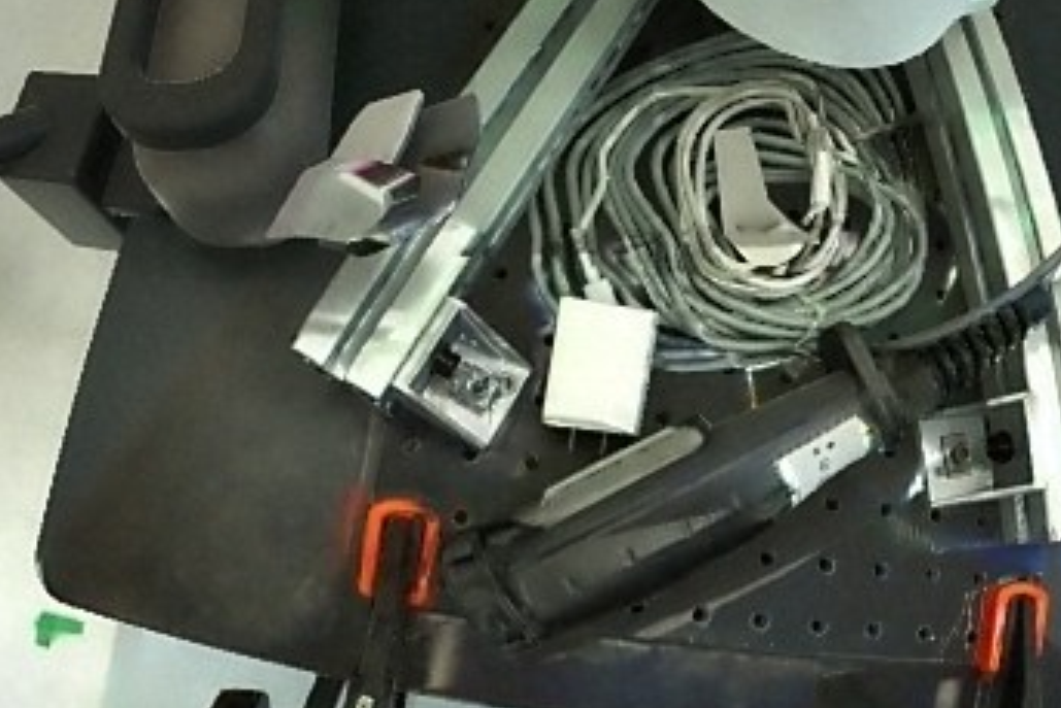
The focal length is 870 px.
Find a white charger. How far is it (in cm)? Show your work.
Pixel: (598, 366)
Opposite edges: (590, 429), (610, 303)
Size in pixels = √((610 − 590)² + (429 − 303)²) = 128 px
Actual size ≈ 4.7 cm
Depth = focal length × actual size ÷ size in pixels = 870 × 4.7 ÷ 128 = 31.9 cm
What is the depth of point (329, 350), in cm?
31.2
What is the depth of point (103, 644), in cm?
103.5
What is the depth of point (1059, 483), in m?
0.289
